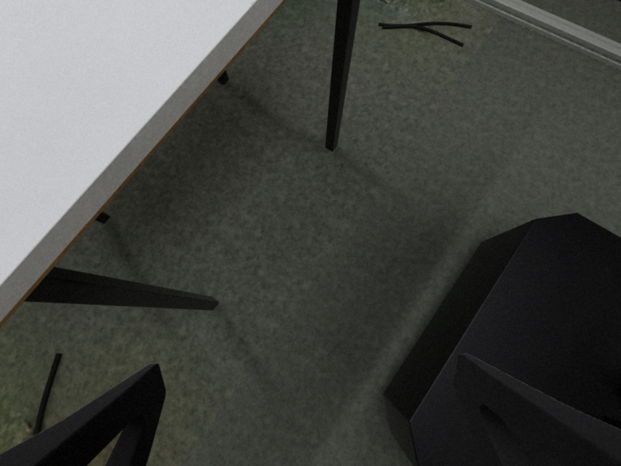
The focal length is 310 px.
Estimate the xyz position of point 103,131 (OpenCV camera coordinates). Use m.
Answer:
(-0.145, -0.070, 0.205)

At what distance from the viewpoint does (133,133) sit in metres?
0.205

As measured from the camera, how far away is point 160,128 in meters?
0.222

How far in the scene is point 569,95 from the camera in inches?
41.18

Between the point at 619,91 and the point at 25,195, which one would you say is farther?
the point at 619,91

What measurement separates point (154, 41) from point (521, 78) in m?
1.208

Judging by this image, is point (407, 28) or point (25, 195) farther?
point (407, 28)

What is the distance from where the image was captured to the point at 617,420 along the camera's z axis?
1.833ft

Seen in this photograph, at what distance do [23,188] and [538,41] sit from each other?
144.4 cm

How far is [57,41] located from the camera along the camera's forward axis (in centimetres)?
22.6

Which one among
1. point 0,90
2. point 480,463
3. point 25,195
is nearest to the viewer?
point 25,195

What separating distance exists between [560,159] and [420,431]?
2.951 feet

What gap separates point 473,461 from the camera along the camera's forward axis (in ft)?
1.836

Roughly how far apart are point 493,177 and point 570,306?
18.20 inches

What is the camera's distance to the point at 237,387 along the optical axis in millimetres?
811

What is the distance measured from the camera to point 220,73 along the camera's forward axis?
261 millimetres

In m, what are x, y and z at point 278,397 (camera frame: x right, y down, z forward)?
(-0.091, 0.439, 0.806)

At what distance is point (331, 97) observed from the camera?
2.519 feet

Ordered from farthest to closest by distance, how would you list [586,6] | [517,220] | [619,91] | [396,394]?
[586,6], [619,91], [517,220], [396,394]

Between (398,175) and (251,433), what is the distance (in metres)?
0.839

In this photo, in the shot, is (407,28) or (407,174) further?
(407,28)

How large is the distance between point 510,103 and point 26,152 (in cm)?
123.0

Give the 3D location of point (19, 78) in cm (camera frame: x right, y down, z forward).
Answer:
(-21.8, -11.5, 21.7)
